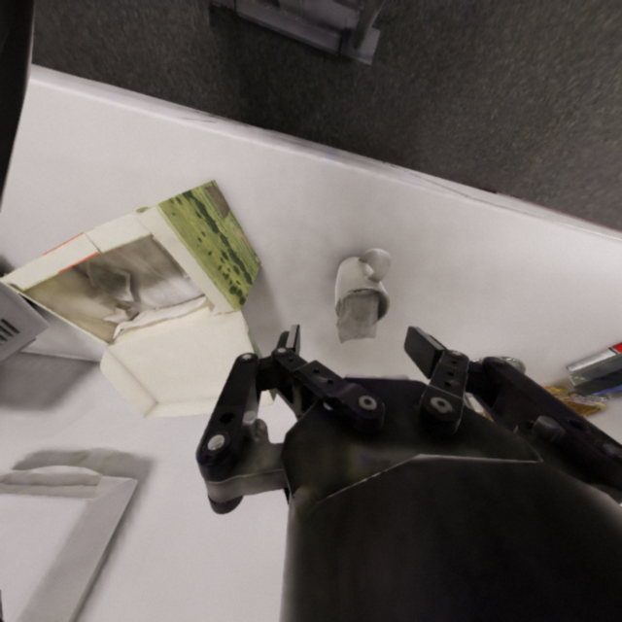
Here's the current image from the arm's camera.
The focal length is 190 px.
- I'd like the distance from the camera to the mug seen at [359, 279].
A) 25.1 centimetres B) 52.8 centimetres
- A
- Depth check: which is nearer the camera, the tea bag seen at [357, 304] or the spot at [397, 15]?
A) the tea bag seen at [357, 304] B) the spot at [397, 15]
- A
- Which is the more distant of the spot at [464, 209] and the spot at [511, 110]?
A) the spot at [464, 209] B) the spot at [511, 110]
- B
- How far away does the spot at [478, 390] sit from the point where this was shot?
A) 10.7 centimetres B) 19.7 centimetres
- A
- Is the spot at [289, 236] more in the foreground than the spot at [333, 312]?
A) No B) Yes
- B
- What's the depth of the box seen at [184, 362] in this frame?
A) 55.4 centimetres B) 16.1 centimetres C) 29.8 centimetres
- C
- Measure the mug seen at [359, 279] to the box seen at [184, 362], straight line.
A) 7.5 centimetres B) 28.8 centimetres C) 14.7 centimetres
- B
